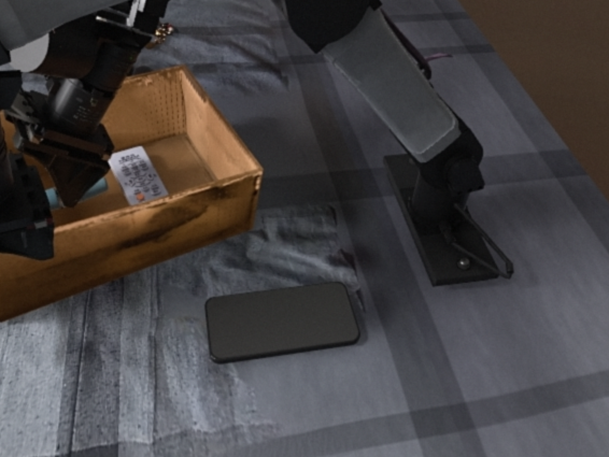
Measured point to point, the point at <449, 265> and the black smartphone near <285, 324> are 7.6 inches apart.
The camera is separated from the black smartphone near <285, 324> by 24.4 inches.
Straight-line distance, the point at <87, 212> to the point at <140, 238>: 5.3 inches.
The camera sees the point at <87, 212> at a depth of 28.3 inches.
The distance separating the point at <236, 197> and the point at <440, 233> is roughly 9.4 inches.
